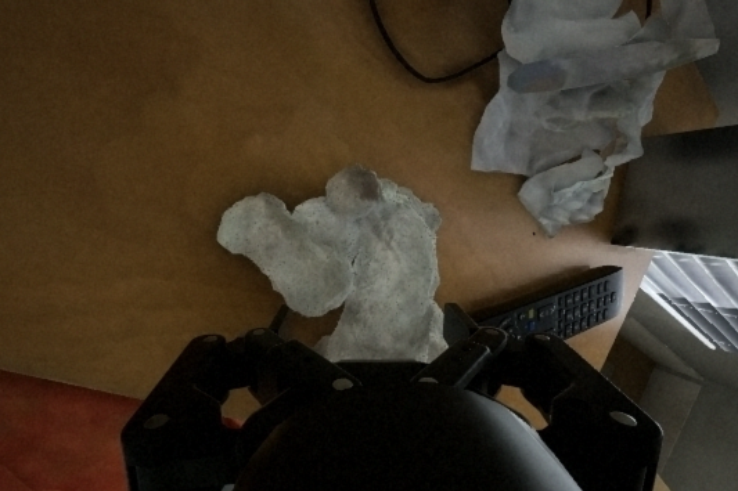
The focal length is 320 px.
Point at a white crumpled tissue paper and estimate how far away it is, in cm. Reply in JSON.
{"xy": [567, 46], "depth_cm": 19.4}
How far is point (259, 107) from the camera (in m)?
0.182
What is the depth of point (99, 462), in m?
0.327
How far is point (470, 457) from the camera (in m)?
0.046
